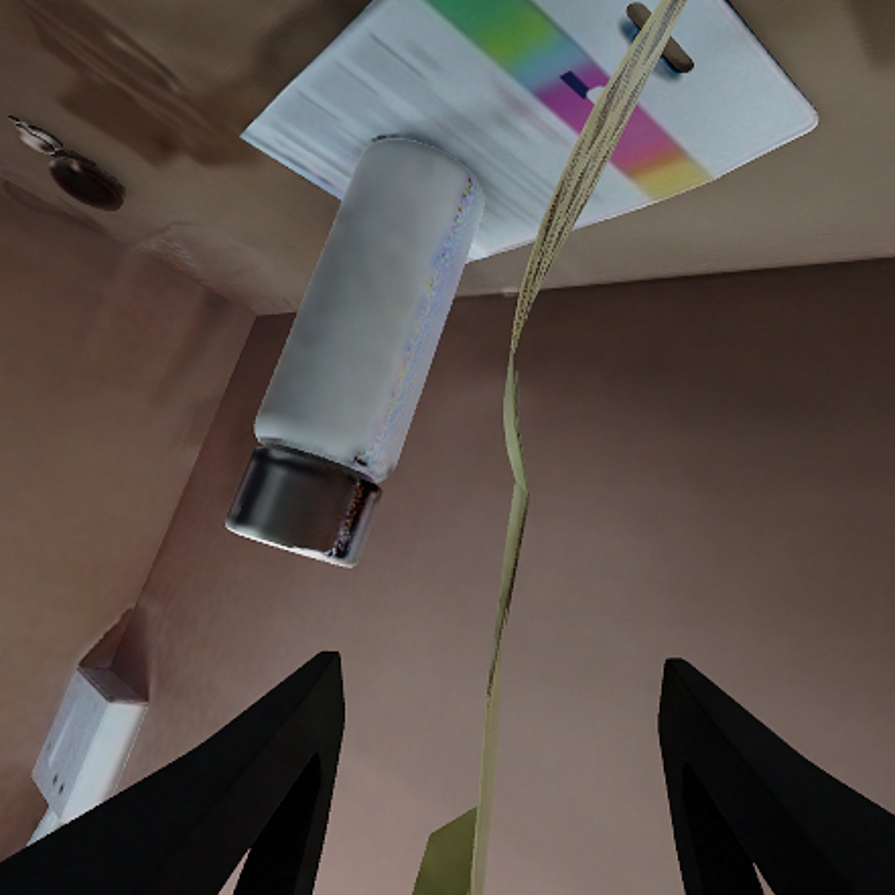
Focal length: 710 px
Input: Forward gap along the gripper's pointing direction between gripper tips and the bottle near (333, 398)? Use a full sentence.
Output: Moving straight along its axis, the tool tip reaches the level of the bottle near (333, 398) after 18.1 cm.
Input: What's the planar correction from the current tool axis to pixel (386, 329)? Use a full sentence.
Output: The horizontal and vertical correction to target pixel (386, 329) is 5.0 cm to the left and 0.6 cm up.
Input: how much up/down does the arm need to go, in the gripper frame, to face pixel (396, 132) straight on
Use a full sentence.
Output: Seen from the wrist camera, pixel (396, 132) sits off the gripper axis vertically, at 8.4 cm up.
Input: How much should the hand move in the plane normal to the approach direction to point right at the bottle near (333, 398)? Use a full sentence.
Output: To line the gripper up with the bottle near (333, 398) in its own frame, it should move 7.0 cm to the left and 1.8 cm down.
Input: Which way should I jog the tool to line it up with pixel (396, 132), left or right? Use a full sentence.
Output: From the hand's current position, pixel (396, 132) is to the left.
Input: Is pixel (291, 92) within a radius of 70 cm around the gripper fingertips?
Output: Yes
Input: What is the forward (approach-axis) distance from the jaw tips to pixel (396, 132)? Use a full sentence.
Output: Along the tool axis, pixel (396, 132) sits beyond the tool tip by 25.6 cm.
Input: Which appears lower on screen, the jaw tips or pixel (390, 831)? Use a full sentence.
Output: Pixel (390, 831) is lower in the photo.
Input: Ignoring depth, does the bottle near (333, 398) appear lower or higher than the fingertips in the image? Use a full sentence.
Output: The bottle near (333, 398) is higher in the image.
